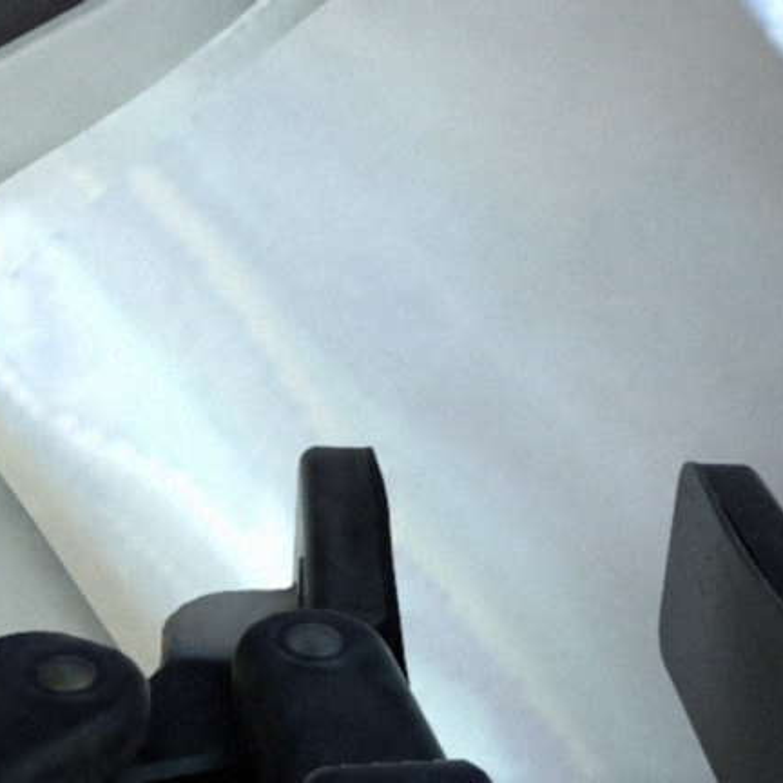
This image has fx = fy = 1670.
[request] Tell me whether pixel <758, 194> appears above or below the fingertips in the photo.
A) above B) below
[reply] A
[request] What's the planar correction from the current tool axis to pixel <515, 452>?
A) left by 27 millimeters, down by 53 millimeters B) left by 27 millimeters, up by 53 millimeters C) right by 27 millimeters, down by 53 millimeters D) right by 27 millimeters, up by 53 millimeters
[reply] C
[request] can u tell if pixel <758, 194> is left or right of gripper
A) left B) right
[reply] B
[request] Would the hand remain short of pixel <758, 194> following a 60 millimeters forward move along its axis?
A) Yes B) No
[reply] A
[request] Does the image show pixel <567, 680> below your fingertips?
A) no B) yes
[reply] B
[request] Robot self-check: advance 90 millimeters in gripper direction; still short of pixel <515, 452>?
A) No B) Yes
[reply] B
